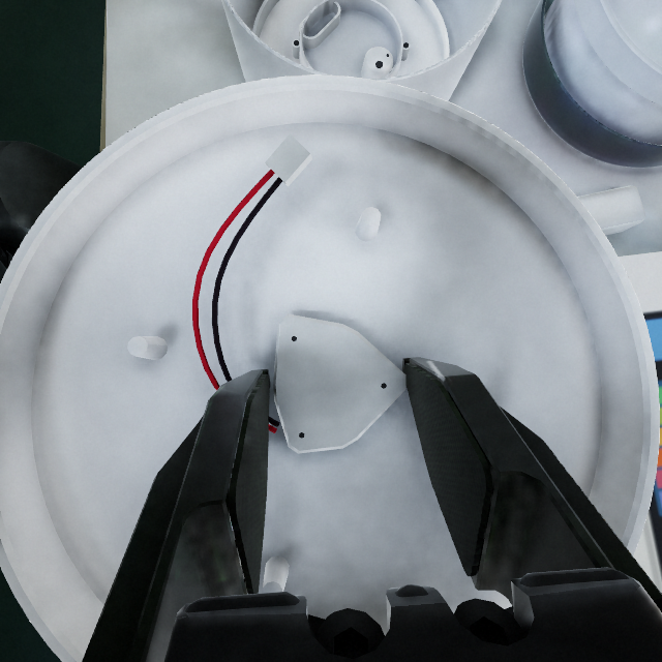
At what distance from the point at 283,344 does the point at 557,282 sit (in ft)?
0.271

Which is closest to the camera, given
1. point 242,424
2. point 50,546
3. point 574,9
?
point 242,424

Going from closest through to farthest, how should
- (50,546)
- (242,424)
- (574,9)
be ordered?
(242,424)
(50,546)
(574,9)

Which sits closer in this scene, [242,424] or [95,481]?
[242,424]

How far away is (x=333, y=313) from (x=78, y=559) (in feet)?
0.314

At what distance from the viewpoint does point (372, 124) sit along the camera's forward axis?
0.116m

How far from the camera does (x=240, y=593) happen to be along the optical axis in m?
0.065

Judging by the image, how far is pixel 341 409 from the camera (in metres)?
0.104

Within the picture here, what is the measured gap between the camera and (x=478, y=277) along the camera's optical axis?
116mm

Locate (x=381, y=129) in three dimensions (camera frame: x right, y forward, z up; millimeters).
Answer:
(15, 118, 60)

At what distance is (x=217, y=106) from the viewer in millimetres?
103

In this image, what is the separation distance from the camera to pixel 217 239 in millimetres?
87

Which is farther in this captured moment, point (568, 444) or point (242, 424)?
point (568, 444)

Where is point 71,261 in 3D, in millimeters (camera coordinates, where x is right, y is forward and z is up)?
(-73, 111, 20)

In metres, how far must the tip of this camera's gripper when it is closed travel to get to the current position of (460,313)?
0.040

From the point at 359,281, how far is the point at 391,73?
251 mm

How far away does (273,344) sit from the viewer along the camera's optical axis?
0.112 meters

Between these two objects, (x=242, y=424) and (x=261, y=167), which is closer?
(x=242, y=424)

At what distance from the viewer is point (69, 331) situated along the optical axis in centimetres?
11.0

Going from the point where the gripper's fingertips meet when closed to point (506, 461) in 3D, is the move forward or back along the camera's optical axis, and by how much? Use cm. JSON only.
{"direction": "back", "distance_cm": 5.2}

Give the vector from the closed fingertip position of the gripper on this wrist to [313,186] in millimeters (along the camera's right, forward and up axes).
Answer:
(-7, 6, 55)

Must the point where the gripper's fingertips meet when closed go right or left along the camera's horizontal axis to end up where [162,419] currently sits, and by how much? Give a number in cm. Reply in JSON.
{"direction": "left", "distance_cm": 4.9}

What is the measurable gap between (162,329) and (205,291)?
0.016m

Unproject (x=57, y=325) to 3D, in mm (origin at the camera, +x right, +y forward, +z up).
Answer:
(-77, 110, 2)

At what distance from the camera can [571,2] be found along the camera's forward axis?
25.9 cm

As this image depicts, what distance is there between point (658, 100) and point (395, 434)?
11.01 inches

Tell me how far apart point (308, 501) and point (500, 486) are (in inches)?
2.53
